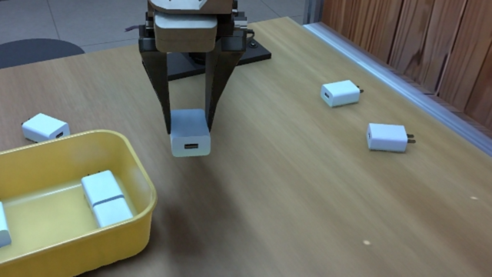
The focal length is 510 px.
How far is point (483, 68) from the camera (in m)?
0.78
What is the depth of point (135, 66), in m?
0.87
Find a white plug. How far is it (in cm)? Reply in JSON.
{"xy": [94, 184], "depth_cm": 58.5}
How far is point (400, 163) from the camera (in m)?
0.68
